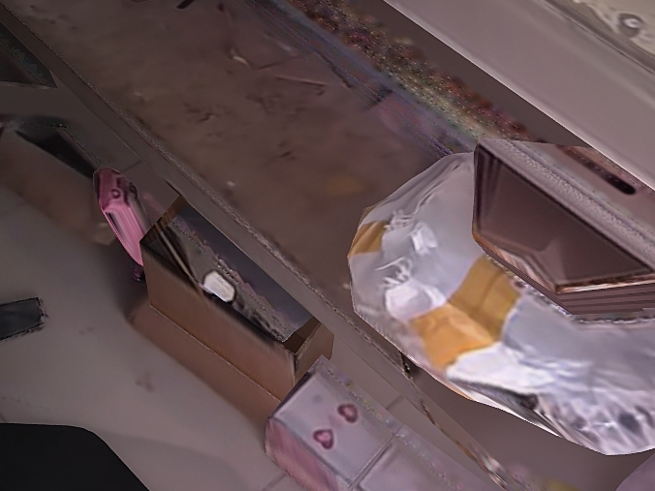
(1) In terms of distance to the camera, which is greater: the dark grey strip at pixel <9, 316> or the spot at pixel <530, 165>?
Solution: The dark grey strip at pixel <9, 316>
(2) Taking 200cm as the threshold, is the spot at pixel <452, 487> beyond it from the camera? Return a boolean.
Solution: False
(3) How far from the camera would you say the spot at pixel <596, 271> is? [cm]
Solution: Around 64.0cm
